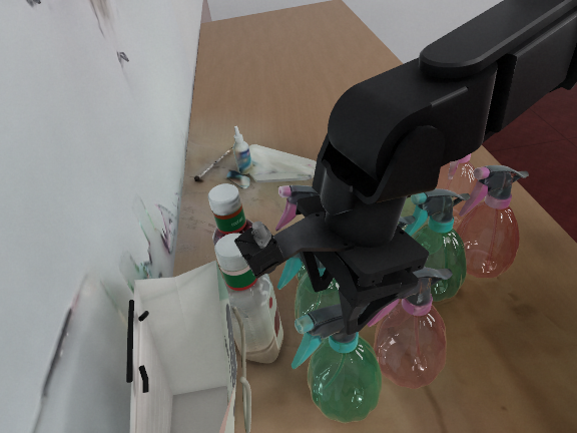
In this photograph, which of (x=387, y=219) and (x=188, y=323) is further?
(x=188, y=323)

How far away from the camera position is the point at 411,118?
249 mm

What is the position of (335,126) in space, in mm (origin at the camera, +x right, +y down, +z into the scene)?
(33, -64, 287)

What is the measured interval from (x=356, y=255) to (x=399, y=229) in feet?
0.187

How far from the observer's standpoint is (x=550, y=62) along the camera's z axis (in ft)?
1.029

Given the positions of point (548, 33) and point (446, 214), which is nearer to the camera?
point (548, 33)

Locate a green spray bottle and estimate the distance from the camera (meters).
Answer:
[334, 374], 0.429 meters

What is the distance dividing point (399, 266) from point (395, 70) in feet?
0.463

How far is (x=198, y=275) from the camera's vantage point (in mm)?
387

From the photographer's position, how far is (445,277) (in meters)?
0.430

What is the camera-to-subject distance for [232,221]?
513 millimetres

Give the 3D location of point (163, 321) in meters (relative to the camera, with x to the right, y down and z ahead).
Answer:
(-0.132, 0.111, 0.420)

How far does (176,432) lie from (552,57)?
1.807 feet

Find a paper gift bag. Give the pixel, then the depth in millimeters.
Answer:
[163,325], 425 millimeters

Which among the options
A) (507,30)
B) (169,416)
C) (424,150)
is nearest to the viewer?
(424,150)

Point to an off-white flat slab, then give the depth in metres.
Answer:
[274,166], 0.882 metres

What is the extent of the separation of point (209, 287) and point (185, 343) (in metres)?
0.094

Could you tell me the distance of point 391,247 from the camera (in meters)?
0.313

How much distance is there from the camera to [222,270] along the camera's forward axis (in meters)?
0.441

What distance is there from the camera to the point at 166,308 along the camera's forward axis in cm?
40.5

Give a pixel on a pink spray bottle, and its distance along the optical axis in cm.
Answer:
(489,239), 56.4 cm

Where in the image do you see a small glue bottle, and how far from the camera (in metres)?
[240, 159], 0.862 metres
